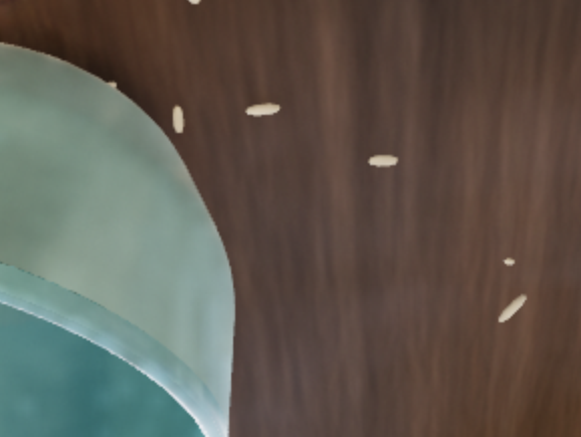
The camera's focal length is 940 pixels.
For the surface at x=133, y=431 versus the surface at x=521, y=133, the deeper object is the surface at x=521, y=133.
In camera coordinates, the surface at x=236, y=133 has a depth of 19.1cm.
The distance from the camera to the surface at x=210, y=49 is 17.9cm.
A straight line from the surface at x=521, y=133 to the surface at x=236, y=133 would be 6.3cm long.
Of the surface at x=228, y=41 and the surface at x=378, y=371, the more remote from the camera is the surface at x=378, y=371.
